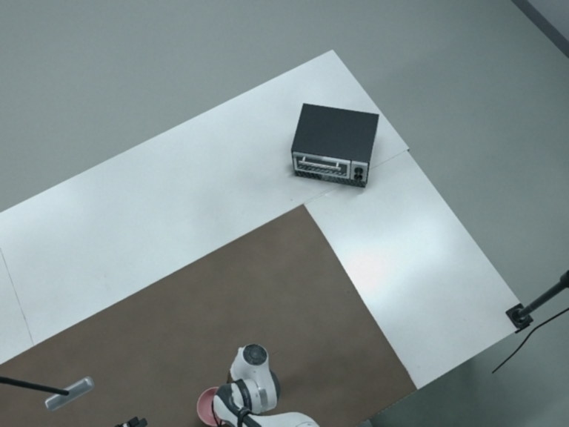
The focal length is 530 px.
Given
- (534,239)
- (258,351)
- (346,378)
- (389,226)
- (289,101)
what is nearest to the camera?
(258,351)

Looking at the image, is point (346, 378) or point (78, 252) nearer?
point (346, 378)

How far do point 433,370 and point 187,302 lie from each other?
0.896 m

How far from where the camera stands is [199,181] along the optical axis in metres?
2.163

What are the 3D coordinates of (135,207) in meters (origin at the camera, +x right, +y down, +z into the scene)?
(-0.597, -0.022, 2.138)

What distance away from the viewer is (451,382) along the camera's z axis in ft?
8.120

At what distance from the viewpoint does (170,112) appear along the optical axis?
3226mm

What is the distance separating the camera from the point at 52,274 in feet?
6.733

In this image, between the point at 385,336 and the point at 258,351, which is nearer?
the point at 258,351

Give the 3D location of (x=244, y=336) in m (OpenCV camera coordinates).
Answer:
(-0.141, 0.436, 1.894)

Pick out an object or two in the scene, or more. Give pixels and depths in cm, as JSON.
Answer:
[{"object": "oven", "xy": [332, 152], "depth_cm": 194.7}]

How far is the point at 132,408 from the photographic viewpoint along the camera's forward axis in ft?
5.992

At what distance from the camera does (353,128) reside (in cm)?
198.0

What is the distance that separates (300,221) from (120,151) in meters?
1.552

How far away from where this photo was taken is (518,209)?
278.9 centimetres

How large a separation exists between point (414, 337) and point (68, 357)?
1.232 m

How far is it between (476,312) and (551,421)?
3.067 feet

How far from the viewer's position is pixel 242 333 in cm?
189.7
